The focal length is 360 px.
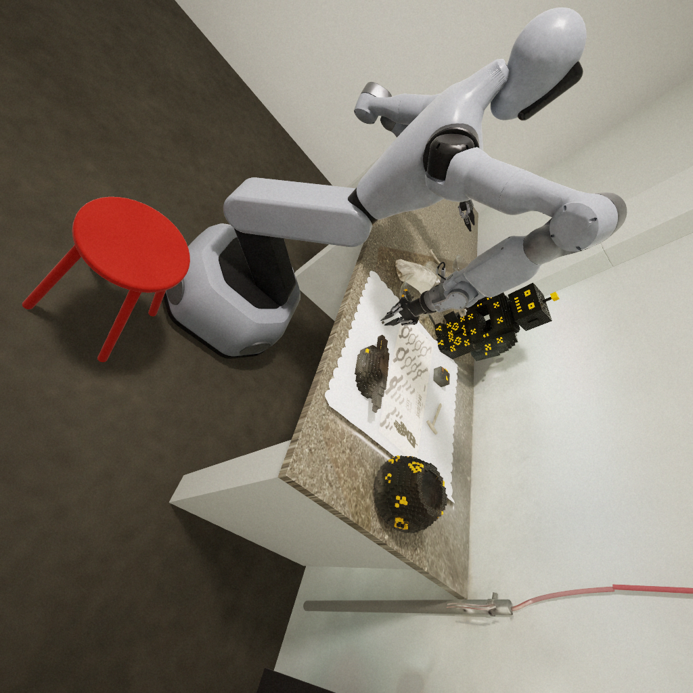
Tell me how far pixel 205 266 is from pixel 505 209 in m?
1.063

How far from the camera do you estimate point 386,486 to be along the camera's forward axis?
2.843 feet

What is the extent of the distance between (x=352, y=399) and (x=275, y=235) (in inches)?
26.37

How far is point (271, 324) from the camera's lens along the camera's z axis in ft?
4.921

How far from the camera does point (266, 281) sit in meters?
1.465

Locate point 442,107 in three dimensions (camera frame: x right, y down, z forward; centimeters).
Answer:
(23.6, -58.7, 88.7)

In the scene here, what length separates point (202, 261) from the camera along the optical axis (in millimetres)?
1367

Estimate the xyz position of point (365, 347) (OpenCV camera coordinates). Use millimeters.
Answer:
(56, 3, 1054)

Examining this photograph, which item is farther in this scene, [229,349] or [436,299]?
[229,349]

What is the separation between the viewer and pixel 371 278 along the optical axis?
4.149 ft

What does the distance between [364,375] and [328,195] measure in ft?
2.074

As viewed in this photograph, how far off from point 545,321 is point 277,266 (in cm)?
99.9

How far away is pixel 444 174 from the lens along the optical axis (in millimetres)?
839

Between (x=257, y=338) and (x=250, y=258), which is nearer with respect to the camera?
(x=250, y=258)

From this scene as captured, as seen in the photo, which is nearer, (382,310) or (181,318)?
(382,310)

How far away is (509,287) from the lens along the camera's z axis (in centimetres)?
84.1

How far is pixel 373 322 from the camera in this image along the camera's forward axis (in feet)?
3.847
